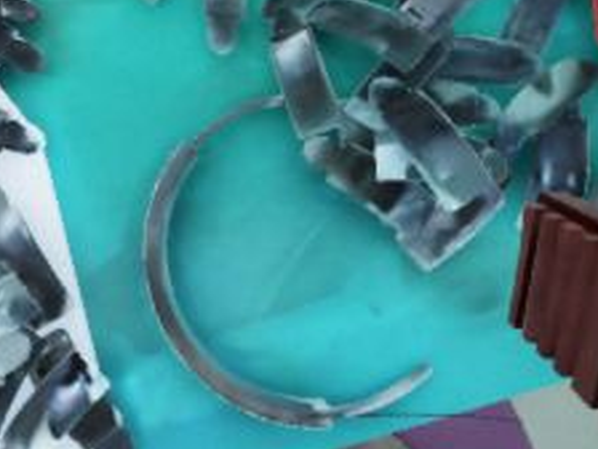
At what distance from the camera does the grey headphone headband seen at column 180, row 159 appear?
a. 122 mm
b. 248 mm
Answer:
b. 248 mm
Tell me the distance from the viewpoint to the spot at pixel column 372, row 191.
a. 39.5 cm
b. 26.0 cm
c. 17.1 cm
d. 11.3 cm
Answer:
b. 26.0 cm
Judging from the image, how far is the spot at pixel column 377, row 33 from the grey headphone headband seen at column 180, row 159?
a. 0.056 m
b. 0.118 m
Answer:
b. 0.118 m
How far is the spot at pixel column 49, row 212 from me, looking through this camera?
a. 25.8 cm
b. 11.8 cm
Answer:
a. 25.8 cm
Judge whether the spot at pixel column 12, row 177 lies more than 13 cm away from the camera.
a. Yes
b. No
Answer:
a. Yes
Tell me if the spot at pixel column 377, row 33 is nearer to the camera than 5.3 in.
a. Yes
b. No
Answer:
b. No
